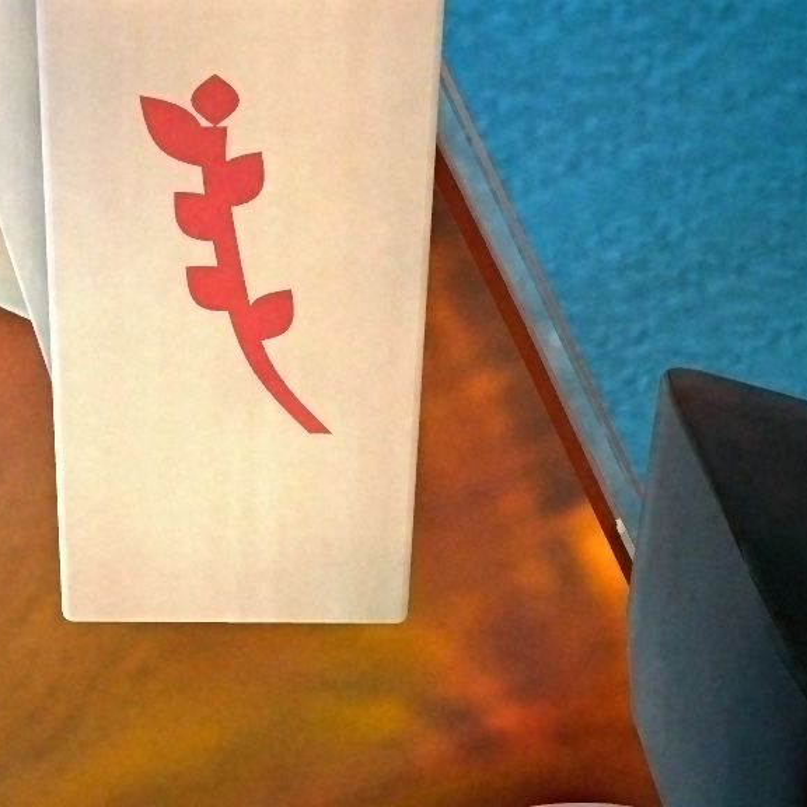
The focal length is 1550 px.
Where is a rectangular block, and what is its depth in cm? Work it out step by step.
Pixel: (234, 125)
Opposite edges: (49, 311), (425, 311)
Apparent size = 425 - 49 = 376 px
Physical size: about 2.9 cm
Distance = focal length * physical size / apparent size = 1550 * 2.9 / 376 = 12.0 cm
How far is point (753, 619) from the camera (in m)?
0.084
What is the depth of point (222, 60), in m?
0.113
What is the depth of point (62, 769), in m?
0.193
